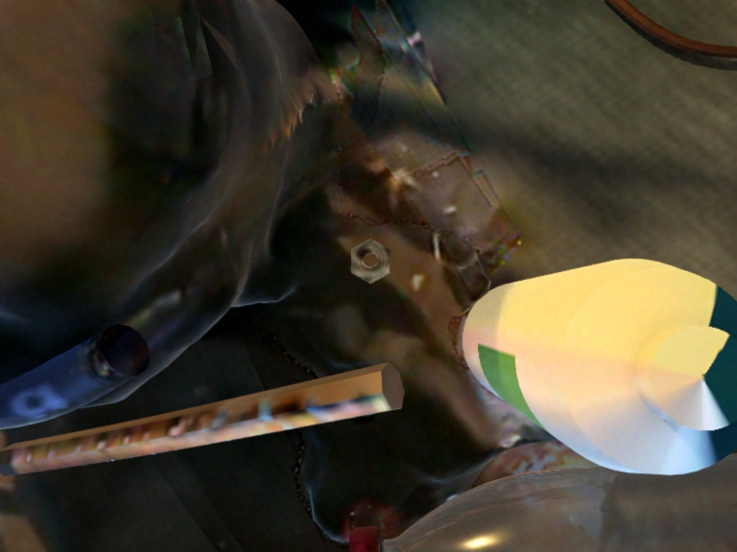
farther from lens, the small metal nut at pixel column 370, row 274 or the white container at pixel column 568, row 352:
the small metal nut
farther from lens, the surface at column 641, row 434 or the surface at column 330, row 415:
the surface at column 641, row 434
farther from lens, the surface at column 622, row 424 or the surface at column 519, row 309:
the surface at column 519, row 309
